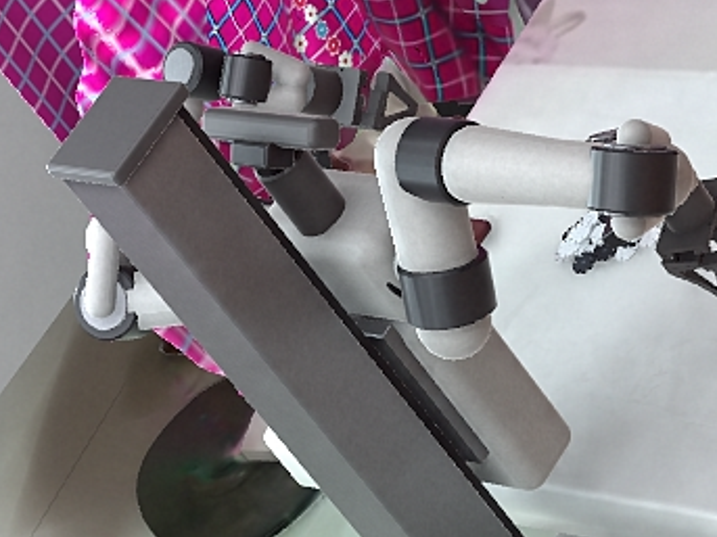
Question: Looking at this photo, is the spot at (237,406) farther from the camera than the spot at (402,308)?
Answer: yes

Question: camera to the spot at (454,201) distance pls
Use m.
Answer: 3.57 m

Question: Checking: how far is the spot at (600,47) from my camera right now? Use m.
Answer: 4.51 m

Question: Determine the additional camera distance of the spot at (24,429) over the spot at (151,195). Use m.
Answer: 1.94 m

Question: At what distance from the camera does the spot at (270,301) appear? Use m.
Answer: 3.63 m

